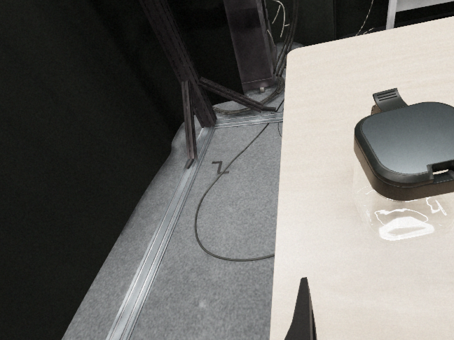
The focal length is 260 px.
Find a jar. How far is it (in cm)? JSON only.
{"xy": [429, 146], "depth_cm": 16.7}
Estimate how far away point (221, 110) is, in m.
1.605
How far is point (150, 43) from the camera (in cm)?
130.4
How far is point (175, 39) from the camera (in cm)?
114.6
